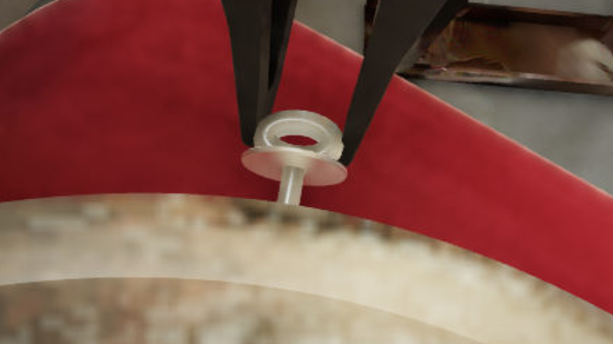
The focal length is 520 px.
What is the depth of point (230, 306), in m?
0.079
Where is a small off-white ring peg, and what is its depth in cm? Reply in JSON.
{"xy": [300, 169], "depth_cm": 13.0}
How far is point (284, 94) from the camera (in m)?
0.205
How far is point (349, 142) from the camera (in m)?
0.132
